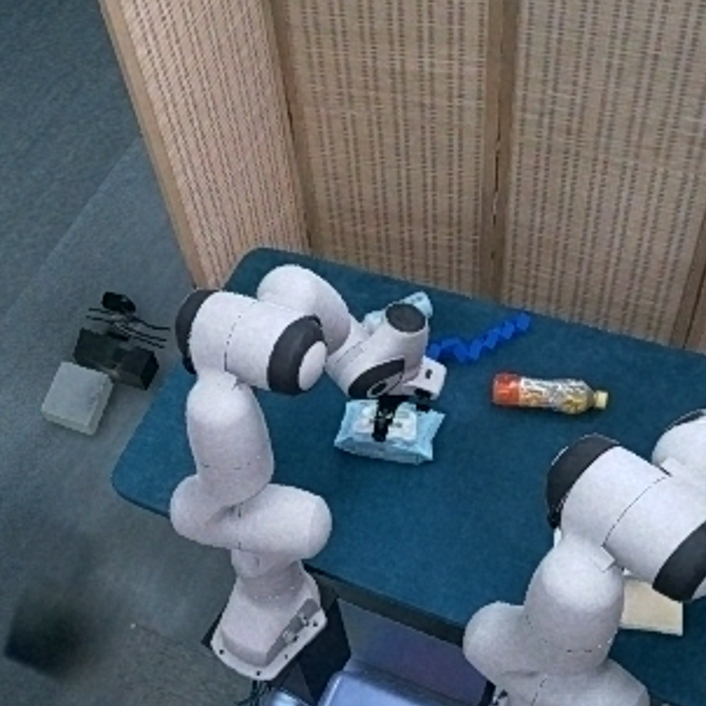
Q: camera-to-light grey box @ (78, 389) minus camera-to-plastic drink bottle @ (536, 391), in feet?
A: roughly 3.4 feet
Q: Report the point-to-point distance between the light grey box @ (78, 389) and the blue snake puzzle @ (478, 349). (Unit: feet)
A: roughly 4.7 feet
Q: i need the depth for the blue snake puzzle @ (478, 349)
(Unit: feet)
A: roughly 6.8 feet
Q: Not the pixel distance, the real one: how far is the point at (681, 405) from the plastic drink bottle @ (536, 391), in feet?
A: roughly 0.9 feet
Q: Give me the range from the camera to the point at (681, 405). (Unit: feet)
A: roughly 6.5 feet
